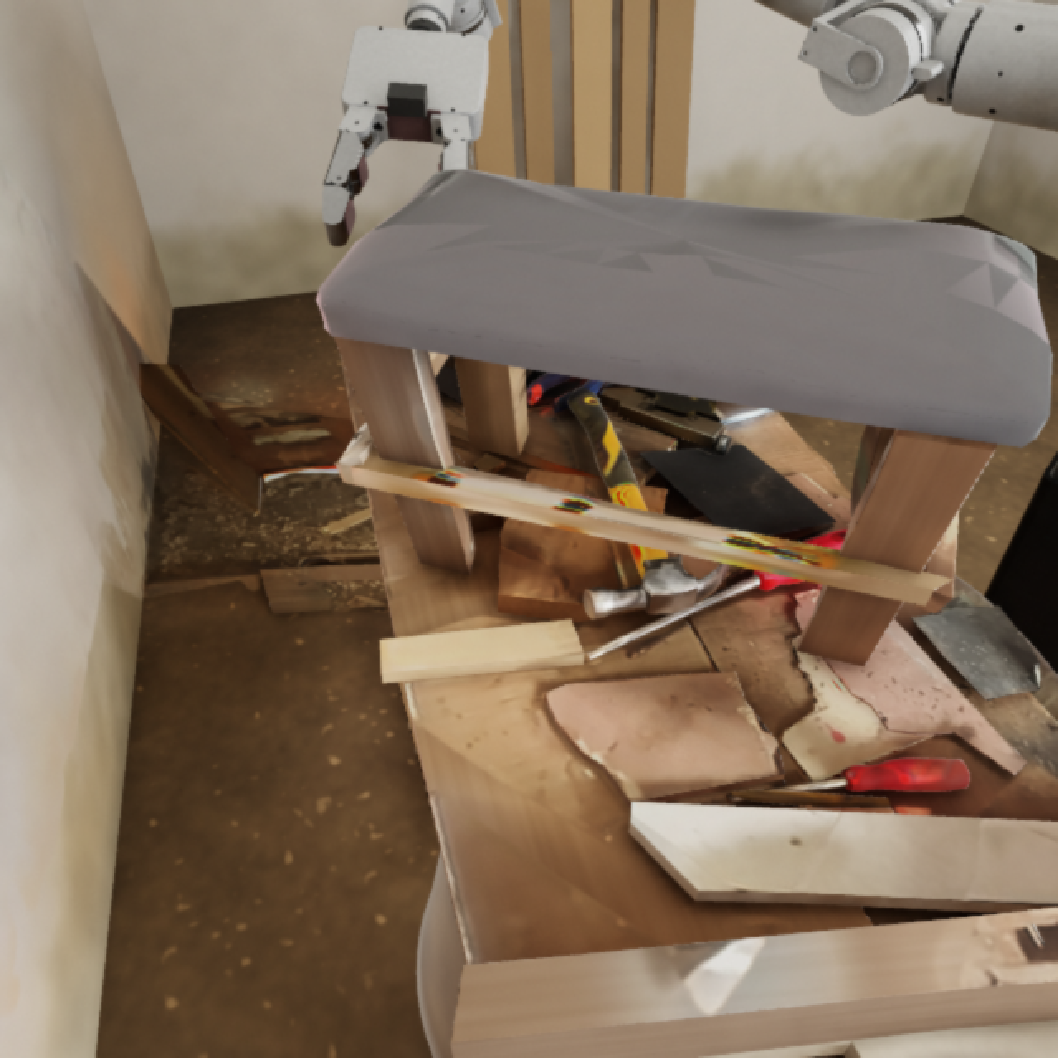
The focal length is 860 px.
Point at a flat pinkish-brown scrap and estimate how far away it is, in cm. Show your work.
Position in the image: (640, 726)
Opposite edges: (575, 750), (760, 719)
Size in the image = √((760 − 575)² + (750 − 719)²) = 188 px
Physical size ≈ 12.9 cm
Distance = focal length × physical size / size in the image = 860 × 12.9 / 188 = 59.0 cm
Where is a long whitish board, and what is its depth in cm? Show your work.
Position in the image: (838, 860)
Opposite edges: (841, 905), (845, 812)
Size in the image = √((845 − 841)² + (905 − 812)²) = 93 px
Physical size ≈ 5.7 cm
Distance = focal length × physical size / size in the image = 860 × 5.7 / 93 = 52.7 cm
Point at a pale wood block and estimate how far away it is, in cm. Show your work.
Position in the image: (556, 638)
Opposite edges: (380, 660), (579, 641)
Size in the image = √((579 − 380)² + (660 − 641)²) = 200 px
Physical size ≈ 14.8 cm
Distance = focal length × physical size / size in the image = 860 × 14.8 / 200 = 63.6 cm
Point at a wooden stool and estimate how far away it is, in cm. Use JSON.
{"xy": [944, 324], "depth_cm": 43.3}
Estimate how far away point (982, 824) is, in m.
0.525
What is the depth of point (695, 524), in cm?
56.0
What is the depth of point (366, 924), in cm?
143.2
